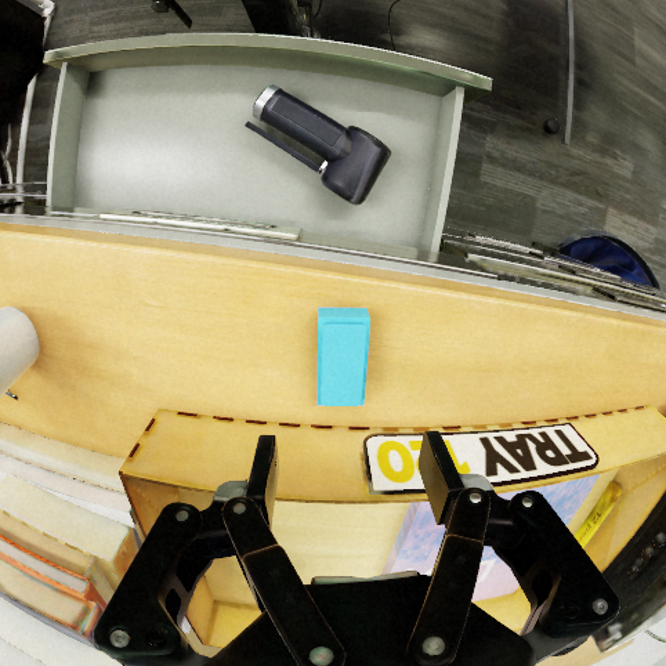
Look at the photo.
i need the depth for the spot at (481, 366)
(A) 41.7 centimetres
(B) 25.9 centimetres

(B) 25.9 centimetres

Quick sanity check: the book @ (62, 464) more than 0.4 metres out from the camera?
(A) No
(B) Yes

(A) No

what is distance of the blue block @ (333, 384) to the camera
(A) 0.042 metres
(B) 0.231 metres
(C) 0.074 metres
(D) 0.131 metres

(B) 0.231 metres

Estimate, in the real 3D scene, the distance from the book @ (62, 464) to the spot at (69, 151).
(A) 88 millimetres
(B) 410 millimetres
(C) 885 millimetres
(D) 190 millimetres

(B) 410 millimetres

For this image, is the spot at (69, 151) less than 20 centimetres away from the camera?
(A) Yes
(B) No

(B) No

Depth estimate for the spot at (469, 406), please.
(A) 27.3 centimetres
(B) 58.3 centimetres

(A) 27.3 centimetres

